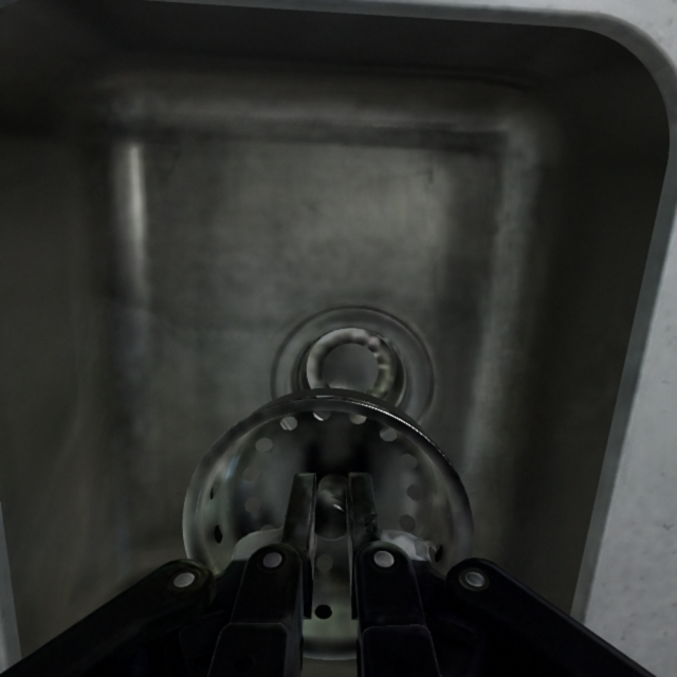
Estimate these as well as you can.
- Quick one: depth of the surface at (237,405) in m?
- About 0.358 m
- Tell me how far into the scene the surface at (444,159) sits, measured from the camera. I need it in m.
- About 0.313 m
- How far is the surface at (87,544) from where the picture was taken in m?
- About 0.327 m
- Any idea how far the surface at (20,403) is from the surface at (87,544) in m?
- About 0.133 m
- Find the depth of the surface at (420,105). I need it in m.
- About 0.294 m
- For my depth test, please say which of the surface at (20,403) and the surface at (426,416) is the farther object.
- The surface at (426,416)
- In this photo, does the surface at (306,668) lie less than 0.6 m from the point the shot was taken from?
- Yep
